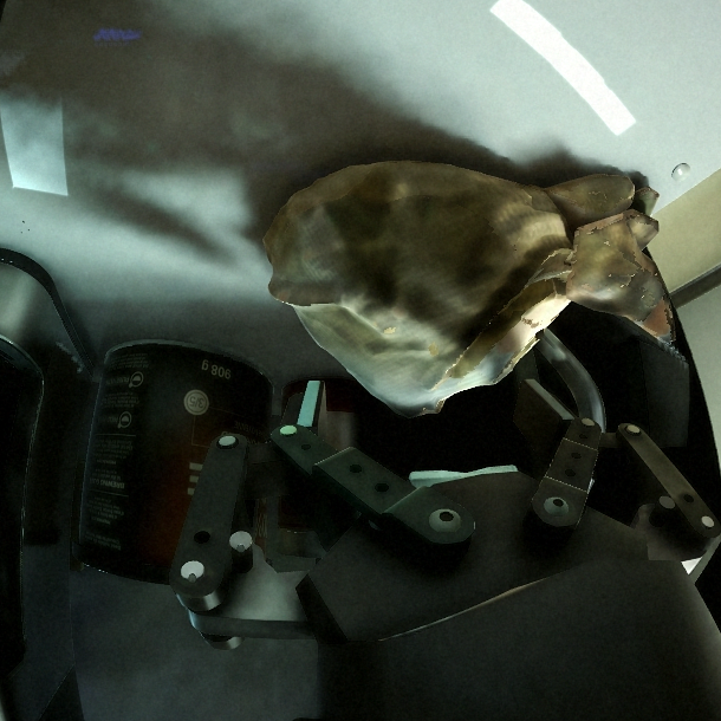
Could you work out the distance between the jug at pixel 562,353 and the crumpled bag at pixel 419,242?
209 millimetres
What depth does the camera see the jug at pixel 562,353 at?
257 millimetres
The surface at 596,210 is how far from the surface at 512,350?
67 millimetres
Tell me whether the crumpled bag at pixel 419,242 is closer to the camera than the surface at 36,268.
yes
Does the surface at 512,350 lie farther from the camera than the surface at 227,687?
no
